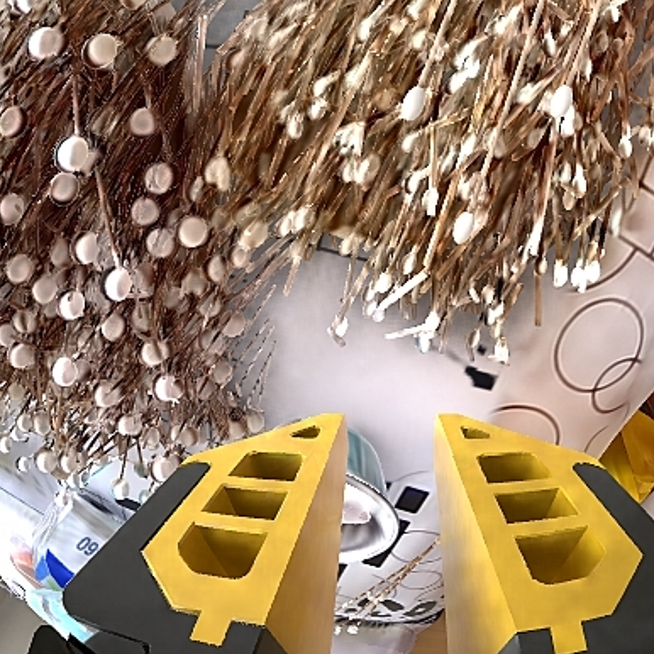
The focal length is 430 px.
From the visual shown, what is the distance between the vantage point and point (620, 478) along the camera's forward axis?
25.4cm

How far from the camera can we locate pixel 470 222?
10.5 cm

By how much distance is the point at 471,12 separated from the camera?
90 mm

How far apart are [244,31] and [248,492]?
12.2 cm

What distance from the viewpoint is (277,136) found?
13.0 cm

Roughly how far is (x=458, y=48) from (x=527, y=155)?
0.128 feet

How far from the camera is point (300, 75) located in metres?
0.12

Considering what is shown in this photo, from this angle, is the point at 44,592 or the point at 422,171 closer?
the point at 422,171

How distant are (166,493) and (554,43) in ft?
0.43

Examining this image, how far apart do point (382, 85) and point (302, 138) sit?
3.4 cm

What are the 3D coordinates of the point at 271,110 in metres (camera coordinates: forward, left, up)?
(0.120, 0.018, 0.065)

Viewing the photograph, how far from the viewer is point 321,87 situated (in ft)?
0.35

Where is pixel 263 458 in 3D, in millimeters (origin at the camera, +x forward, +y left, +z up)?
(78, 12, -25)

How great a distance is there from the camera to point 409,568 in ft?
0.82

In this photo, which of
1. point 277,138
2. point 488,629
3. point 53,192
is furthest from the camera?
point 277,138

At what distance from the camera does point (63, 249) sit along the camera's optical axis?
0.13 metres

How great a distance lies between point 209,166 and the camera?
4.92 inches

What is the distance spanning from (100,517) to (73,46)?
0.33 metres

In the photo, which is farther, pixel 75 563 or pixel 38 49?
pixel 75 563

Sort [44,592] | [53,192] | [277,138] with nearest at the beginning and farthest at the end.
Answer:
[53,192], [277,138], [44,592]

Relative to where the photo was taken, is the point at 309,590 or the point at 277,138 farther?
the point at 277,138

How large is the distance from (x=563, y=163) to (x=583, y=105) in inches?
0.73

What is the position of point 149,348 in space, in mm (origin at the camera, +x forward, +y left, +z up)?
(143, 62, -8)
